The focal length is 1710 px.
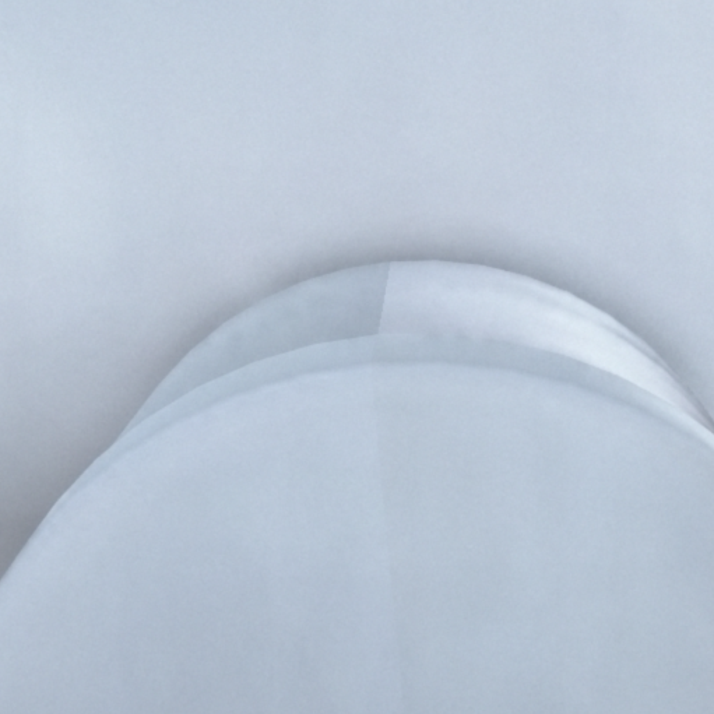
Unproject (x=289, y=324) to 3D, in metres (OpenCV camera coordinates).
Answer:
(-0.005, -0.002, 0.125)

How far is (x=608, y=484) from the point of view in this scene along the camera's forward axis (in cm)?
9.9

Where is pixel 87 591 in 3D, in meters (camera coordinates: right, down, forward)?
(-0.016, 0.014, 0.102)

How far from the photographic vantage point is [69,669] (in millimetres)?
102

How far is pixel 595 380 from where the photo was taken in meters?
0.103

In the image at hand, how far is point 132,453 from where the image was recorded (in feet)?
0.331

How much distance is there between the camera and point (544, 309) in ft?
0.429

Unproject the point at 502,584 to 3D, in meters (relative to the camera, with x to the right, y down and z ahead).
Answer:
(0.009, 0.013, 0.100)

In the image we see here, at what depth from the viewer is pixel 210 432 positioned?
100 millimetres

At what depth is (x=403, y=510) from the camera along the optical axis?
100mm

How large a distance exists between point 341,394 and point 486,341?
1.3 cm

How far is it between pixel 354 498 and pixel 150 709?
1.8 centimetres

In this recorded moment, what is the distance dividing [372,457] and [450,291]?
0.112 feet

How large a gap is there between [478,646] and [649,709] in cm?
1.1

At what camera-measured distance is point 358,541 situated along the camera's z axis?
10.0 centimetres

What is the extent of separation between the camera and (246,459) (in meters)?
0.100

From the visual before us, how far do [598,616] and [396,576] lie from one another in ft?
0.040
